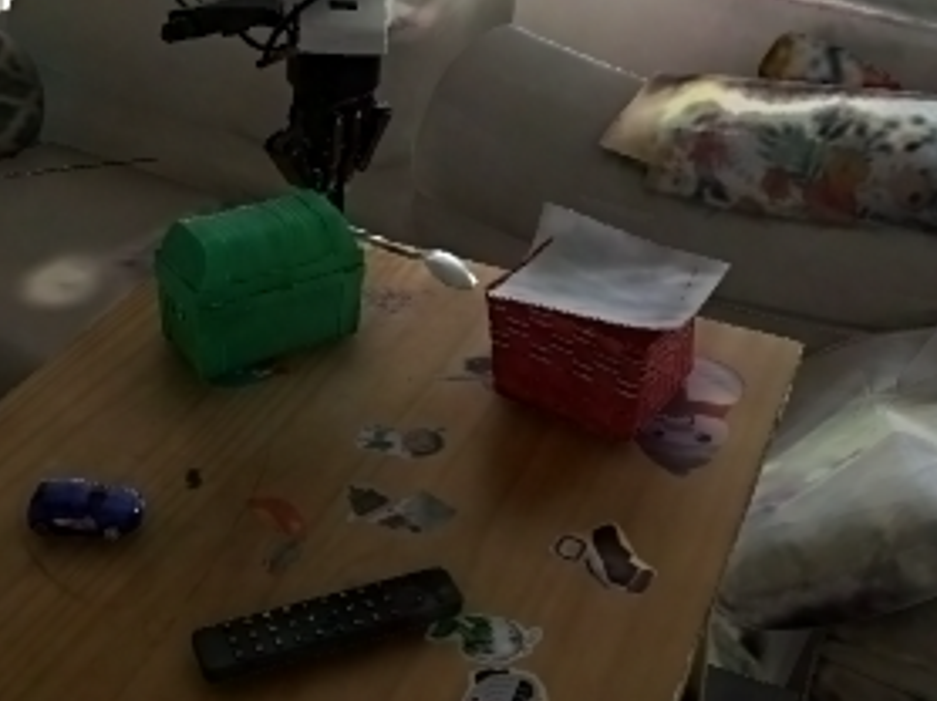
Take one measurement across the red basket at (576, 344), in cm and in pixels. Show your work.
Physical size ≈ 15.6 cm
Edge pixels: (486, 293), (670, 398)
Apparent size = √((670 - 486)² + (398 - 293)²) = 212 px
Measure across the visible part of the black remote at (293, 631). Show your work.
Physical size ≈ 15.4 cm
Edge pixels: (195, 658), (457, 588)
Apparent size = √((457 - 195)² + (658 - 588)²) = 271 px
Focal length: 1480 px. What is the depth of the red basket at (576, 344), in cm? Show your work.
Distance from the camera = focal length × physical size / apparent size = 1480 × 15.6 / 212 = 108.9 cm
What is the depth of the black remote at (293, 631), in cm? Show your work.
Distance from the camera = focal length × physical size / apparent size = 1480 × 15.4 / 271 = 84.1 cm
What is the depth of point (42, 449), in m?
0.979
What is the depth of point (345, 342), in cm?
111.8
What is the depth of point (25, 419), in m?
1.007
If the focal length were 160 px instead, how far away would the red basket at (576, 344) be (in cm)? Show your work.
Distance from the camera = focal length × physical size / apparent size = 160 × 15.6 / 212 = 11.8 cm
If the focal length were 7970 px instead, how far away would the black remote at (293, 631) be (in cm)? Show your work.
Distance from the camera = focal length × physical size / apparent size = 7970 × 15.4 / 271 = 452.9 cm
